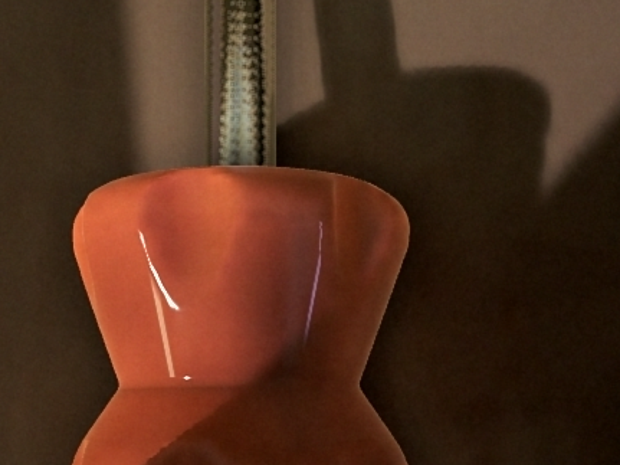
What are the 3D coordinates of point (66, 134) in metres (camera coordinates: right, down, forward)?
(-0.026, -0.011, 0.127)

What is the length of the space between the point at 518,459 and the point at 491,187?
1.05 inches

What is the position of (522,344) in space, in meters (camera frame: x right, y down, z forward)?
(0.021, 0.011, 0.115)

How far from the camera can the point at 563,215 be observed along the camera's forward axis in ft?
0.375

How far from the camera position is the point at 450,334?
11.6cm

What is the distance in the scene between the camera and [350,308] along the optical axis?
3.80 inches

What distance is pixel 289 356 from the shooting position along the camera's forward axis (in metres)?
0.094

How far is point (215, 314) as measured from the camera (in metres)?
0.092

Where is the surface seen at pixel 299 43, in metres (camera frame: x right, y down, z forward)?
(-0.001, -0.019, 0.121)

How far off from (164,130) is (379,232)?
0.035m

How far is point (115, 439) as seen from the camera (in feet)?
0.306

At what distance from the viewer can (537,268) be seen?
11.5 cm

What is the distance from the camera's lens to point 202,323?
93mm

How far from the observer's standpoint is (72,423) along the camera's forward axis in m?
0.126
